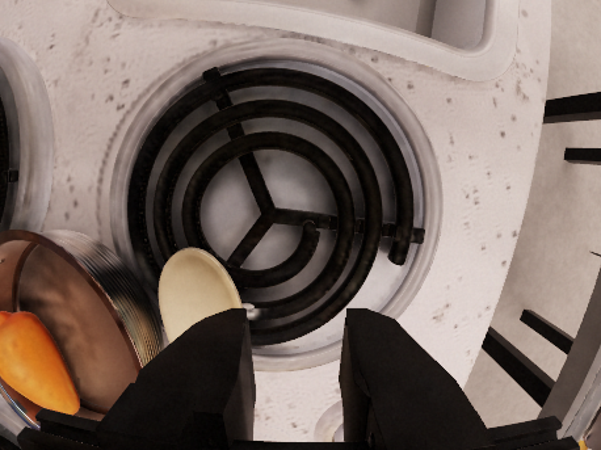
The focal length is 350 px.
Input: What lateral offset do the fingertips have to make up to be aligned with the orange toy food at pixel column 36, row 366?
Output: 109 mm to the left
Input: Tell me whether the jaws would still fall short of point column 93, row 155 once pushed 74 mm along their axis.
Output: No
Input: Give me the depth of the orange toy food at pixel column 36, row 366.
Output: 108 mm
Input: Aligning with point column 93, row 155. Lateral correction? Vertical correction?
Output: 87 mm to the left, then 56 mm up
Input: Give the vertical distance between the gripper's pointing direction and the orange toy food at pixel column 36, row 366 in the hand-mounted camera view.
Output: 23 mm down
